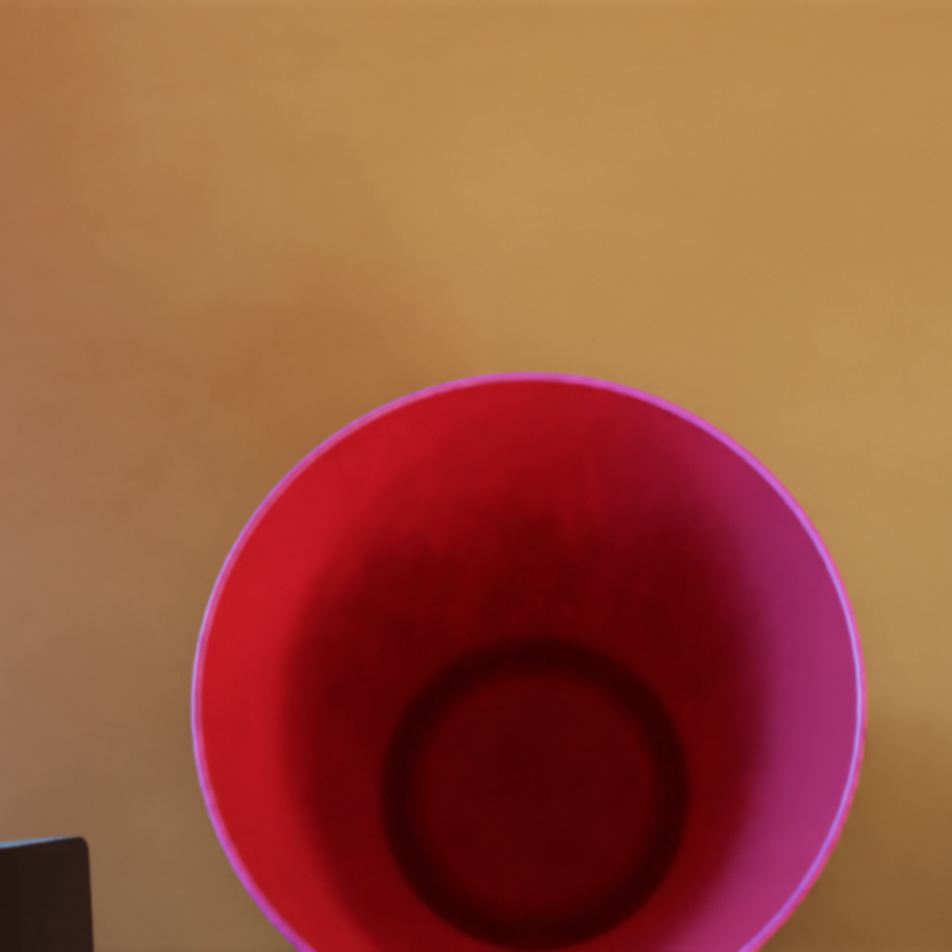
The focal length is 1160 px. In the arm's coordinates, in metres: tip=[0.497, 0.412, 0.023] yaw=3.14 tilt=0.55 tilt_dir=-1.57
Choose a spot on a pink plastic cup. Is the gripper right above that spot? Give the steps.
Pink plastic cup: pixel (619, 618)
Where the gripper would land: (533, 935)
Gap right in the image ≈ 0.016 m
Gap up in the image ≈ 0.051 m
Image right, in the arm's axes = (cos(yaw), sin(yaw)) = (cos(3.14), sin(3.14)) = (-1.000, 0.002)
Image up, in the arm's axes = (-sin(yaw), cos(yaw)) = (-0.002, -1.000)
Move = gap right × image right + gap up × image up = 0.016 × (-1.000, 0.002) + 0.051 × (-0.002, -1.000) = (-0.016, -0.051) m
Goal = tip + move = (0.497, 0.412) + (-0.016, -0.051) = (0.481, 0.361) m
Distance to move = √((-0.016)² + (-0.051)²) = 0.053 m
Lined up (within 0.02 m)? 0.053 ≥ 0.02, so no
